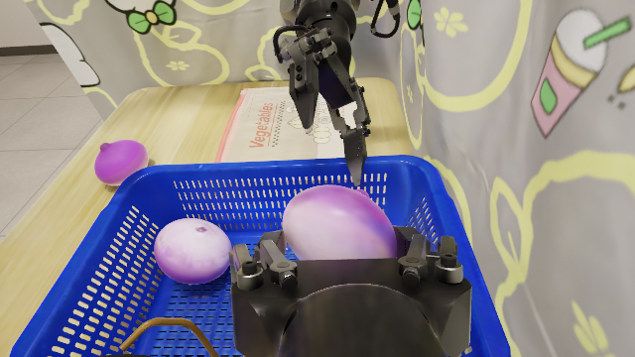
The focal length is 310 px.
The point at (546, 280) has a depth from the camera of 20 cm.
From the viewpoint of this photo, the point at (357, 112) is 32 cm away.
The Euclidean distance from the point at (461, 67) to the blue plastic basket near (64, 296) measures 41 cm.
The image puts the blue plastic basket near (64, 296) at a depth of 25 cm.
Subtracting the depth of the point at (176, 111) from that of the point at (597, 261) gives -47 cm.
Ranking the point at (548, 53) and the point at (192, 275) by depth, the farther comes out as the point at (192, 275).
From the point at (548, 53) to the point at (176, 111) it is 62 cm.
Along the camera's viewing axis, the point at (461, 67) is 30 cm out.
